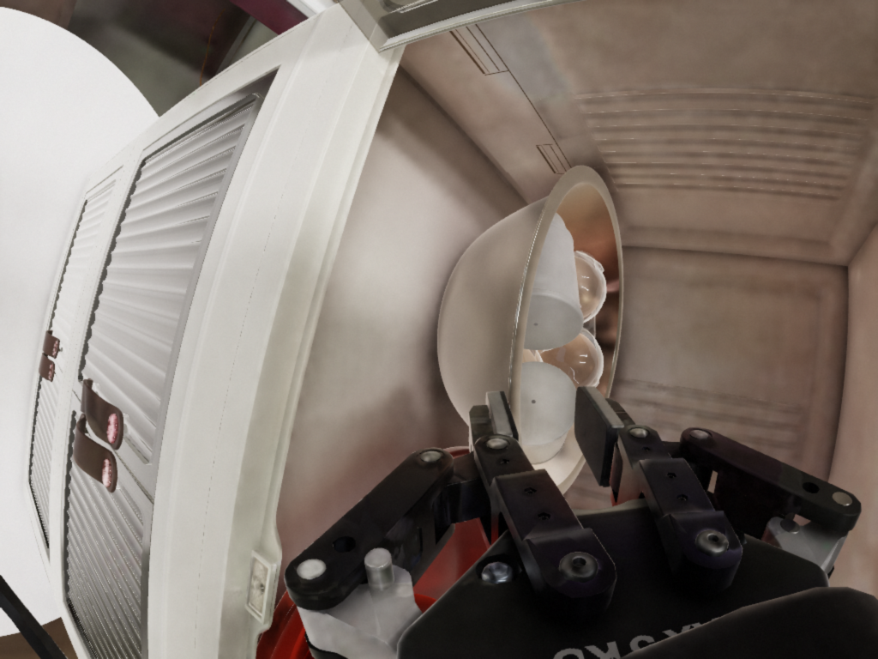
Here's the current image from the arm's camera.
Aligning the fingers with the spot at pixel (368, 201), as seen in the wrist camera, takes a vertical move of 0.080 m up.
Relative to the gripper's fingertips, the spot at pixel (826, 442) is positioned 0.242 m right, 0.064 m down and 0.053 m forward.
Depth-wise, along the approach, the spot at pixel (568, 250) lies in front of the fingers by 0.060 m.
Lining up the fingers on the spot at pixel (568, 250) means moving them 0.025 m right and 0.057 m up.
Along where the gripper points, the separation between its tips and the spot at pixel (368, 201) is 0.052 m.
I need to move sideways to line up with the spot at pixel (368, 201), and the move is 0.070 m left.
